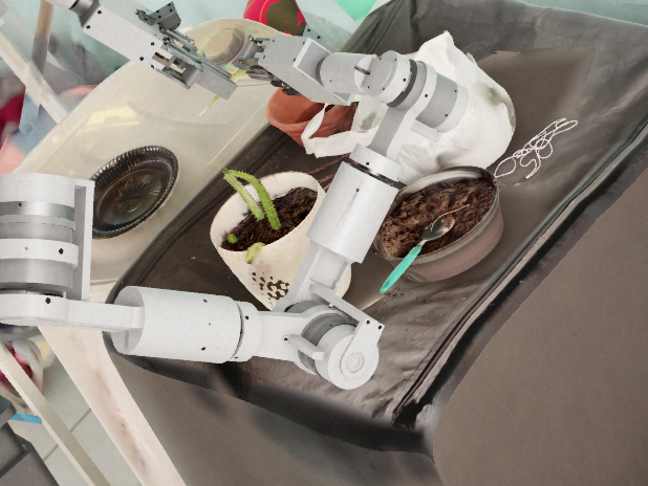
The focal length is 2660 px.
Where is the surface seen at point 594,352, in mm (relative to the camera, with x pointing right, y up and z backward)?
(332, -135, -3276)

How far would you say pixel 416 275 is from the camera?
129.20 inches

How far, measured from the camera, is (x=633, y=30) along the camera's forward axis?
345.8 cm

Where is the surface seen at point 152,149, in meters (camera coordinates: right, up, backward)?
(-0.251, 0.137, -3.903)

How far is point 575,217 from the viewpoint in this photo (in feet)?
10.607

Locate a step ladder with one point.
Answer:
(80, 459)

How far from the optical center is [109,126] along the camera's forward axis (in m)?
4.057

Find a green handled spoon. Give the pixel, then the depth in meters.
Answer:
(447, 224), 3.305 meters

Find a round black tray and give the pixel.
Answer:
[132,191]

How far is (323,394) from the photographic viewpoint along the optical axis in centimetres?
324.6

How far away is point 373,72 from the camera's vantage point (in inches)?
117.86

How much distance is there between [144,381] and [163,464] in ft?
1.791

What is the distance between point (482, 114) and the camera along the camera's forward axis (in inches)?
133.22

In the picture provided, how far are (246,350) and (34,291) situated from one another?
0.269m

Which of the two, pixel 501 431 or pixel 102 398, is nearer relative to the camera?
pixel 501 431

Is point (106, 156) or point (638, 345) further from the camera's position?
point (106, 156)

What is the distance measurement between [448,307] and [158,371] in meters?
0.454

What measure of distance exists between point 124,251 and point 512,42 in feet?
2.131

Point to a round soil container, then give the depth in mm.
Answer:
(450, 256), 3246 mm

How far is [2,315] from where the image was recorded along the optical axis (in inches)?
107.60

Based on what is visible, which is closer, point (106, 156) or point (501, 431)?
point (501, 431)
